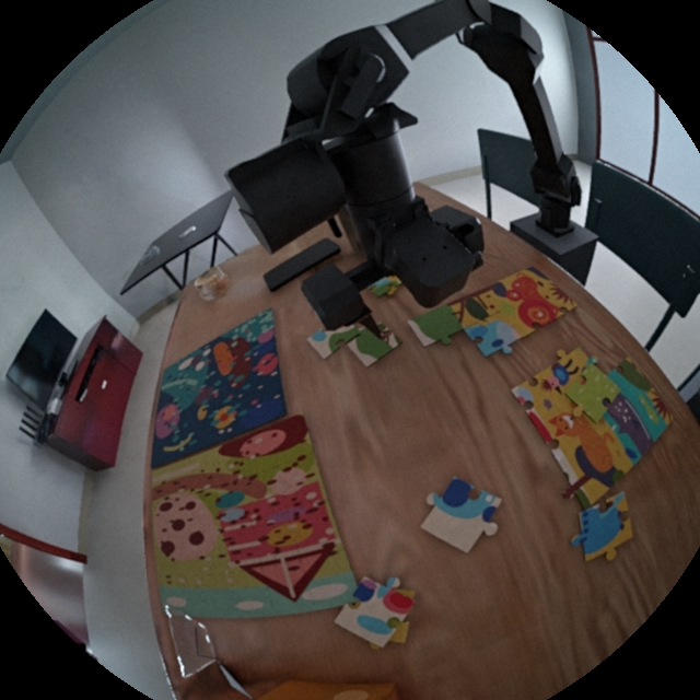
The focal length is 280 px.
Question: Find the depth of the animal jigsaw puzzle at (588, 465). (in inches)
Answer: Approximately 7.2 in

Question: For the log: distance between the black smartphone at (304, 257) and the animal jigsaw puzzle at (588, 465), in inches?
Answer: Approximately 23.1 in

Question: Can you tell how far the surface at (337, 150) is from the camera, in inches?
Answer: Approximately 5.8 in

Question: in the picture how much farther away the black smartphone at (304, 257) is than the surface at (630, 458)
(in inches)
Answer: Approximately 15.6 in

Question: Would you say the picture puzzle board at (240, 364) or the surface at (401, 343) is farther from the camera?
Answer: The picture puzzle board at (240, 364)

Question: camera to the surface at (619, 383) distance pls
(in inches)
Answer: Approximately 8.3 in

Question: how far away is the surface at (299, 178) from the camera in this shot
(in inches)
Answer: Approximately 5.5 in

